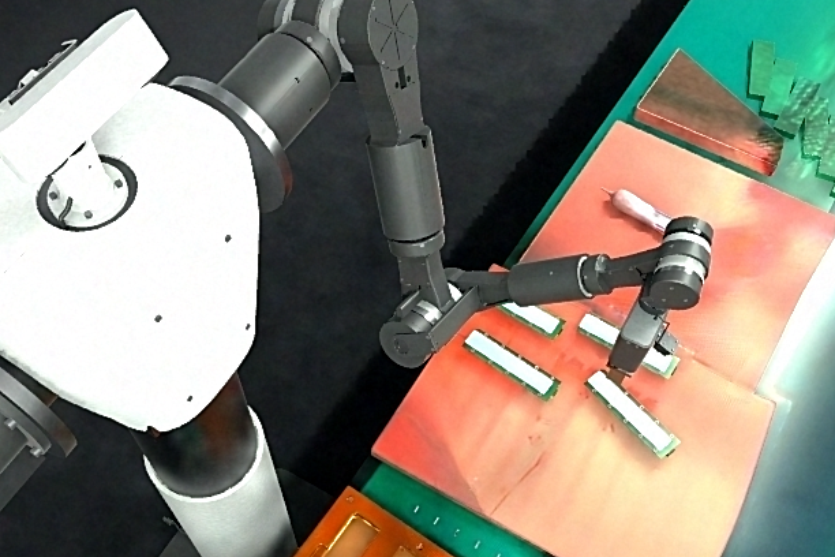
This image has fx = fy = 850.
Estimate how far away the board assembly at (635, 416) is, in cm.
128.3
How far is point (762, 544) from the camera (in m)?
1.262
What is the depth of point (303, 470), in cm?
213.1
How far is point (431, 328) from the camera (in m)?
1.105
